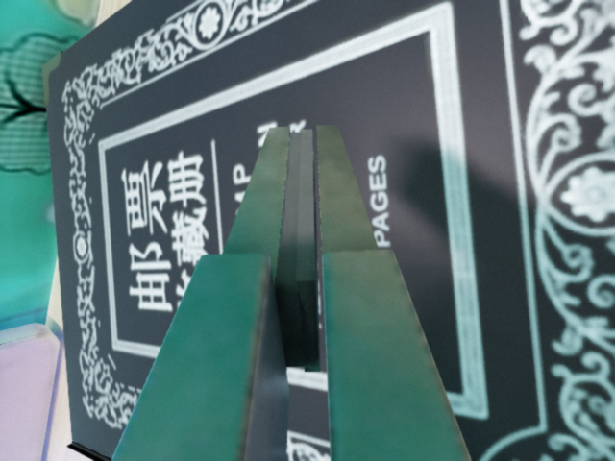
Distance of the spot at pixel <125, 212> from the gripper fingertips?
[A] 16.4 cm
[B] 35.5 cm
-> [A] 16.4 cm
What's nearer the fingertips, the spot at pixel <463, 8> or the spot at pixel <1, 410>?
[A] the spot at pixel <463, 8>
[B] the spot at pixel <1, 410>
-> [A] the spot at pixel <463, 8>
